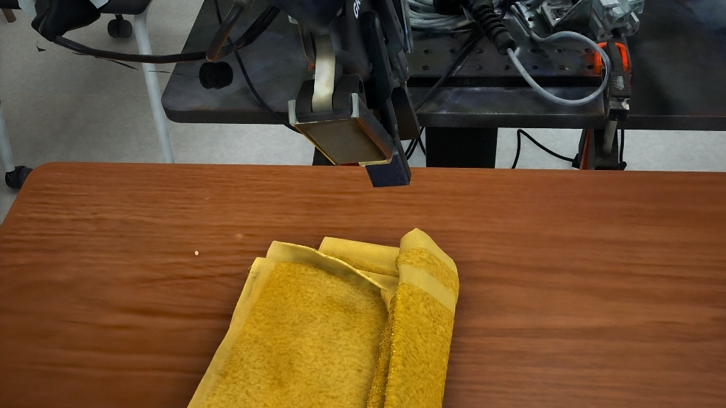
The estimated depth of the grey cable at 569,103 from the camera is 26 inches.
The depth of the point at 166,151 is 59 inches.
Ranking the point at 376,4 and the point at 659,312 by depth, the farther comes out as the point at 659,312.
From the viewpoint, the point at 155,113 is farther than the point at 288,320 by approximately 39 inches.
